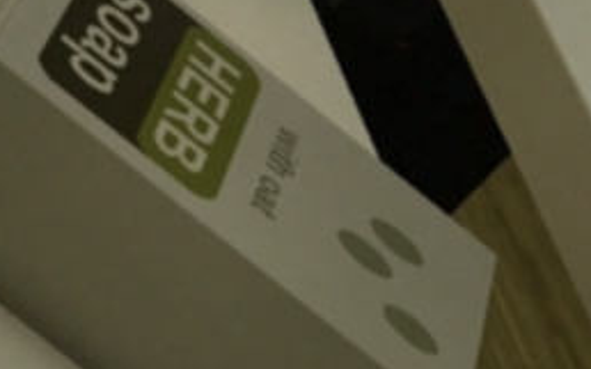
From the camera, how far is the small cardboard box @ x=225, y=305? Answer in cm.
Answer:
54.0
the depth at the spot at x=69, y=122? Answer in cm.
Answer:
52.8
please estimate depth for the spot at x=156, y=303
Answer in cm.
Answer:
54.2
The spot at x=420, y=202 — depth? Answer in cm.
Answer:
60.0
How far from the camera would you say the spot at x=282, y=248 is? Answer in cm.
Answer:
54.6
